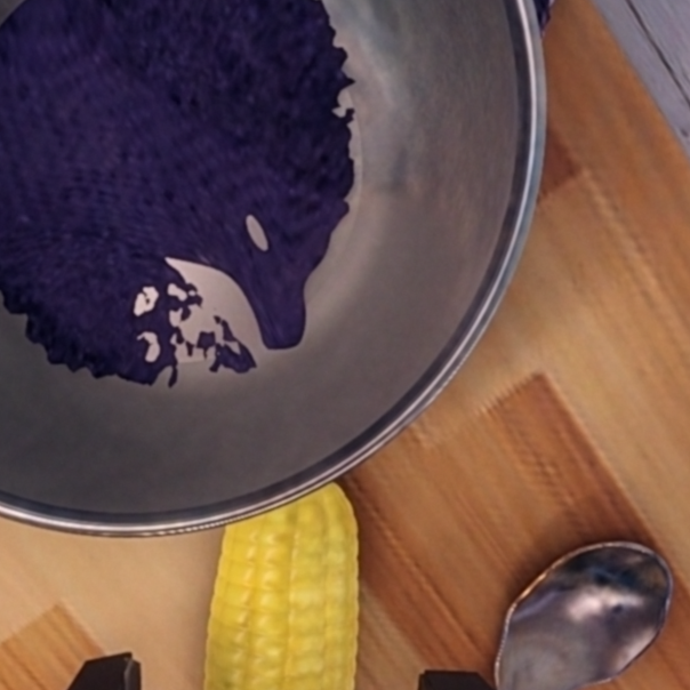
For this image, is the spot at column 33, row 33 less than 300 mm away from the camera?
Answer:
Yes.
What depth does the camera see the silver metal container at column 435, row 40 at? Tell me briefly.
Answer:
Depth: 167 mm.
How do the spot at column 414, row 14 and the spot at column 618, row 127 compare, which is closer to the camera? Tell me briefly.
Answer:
The spot at column 414, row 14 is nearer the lens.
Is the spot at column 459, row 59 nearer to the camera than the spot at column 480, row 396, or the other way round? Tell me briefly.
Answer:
The nearer one is the spot at column 459, row 59.
